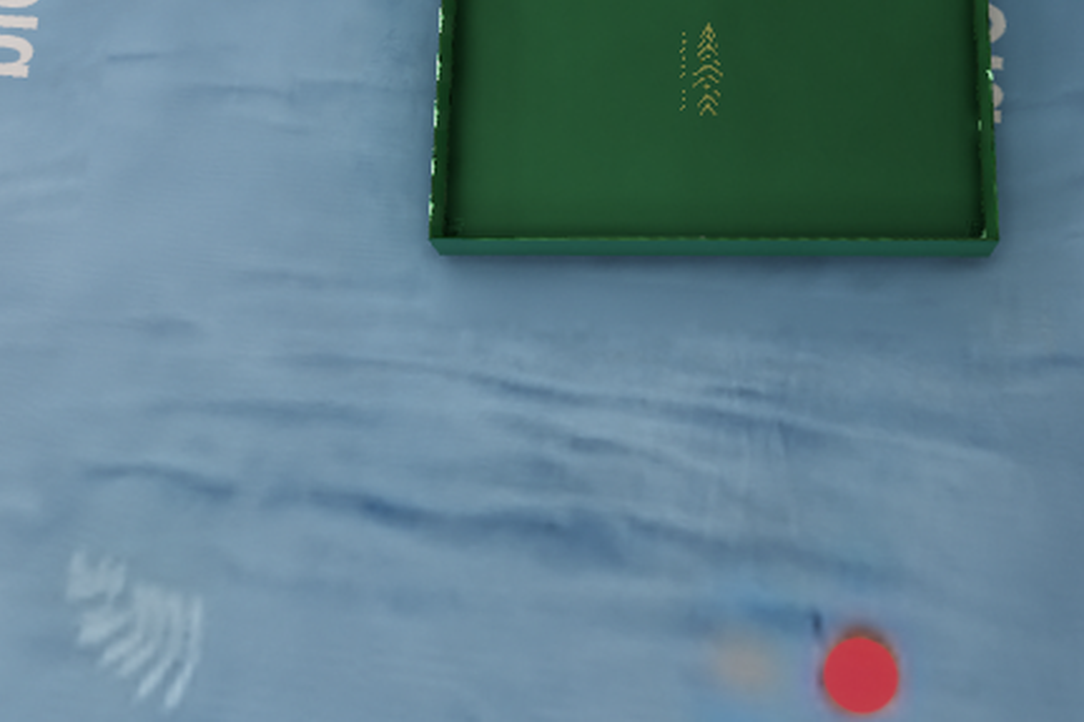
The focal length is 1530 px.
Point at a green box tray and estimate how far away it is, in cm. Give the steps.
Pixel: (761, 116)
Edge pixels: (437, 58), (990, 58)
Size in pixels = 990 − 437 = 553 px
Physical size ≈ 31.4 cm
Distance = focal length × physical size / size in pixels = 1530 × 31.4 / 553 = 86.9 cm
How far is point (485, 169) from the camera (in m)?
0.88
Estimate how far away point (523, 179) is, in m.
0.87
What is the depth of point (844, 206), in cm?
84.3
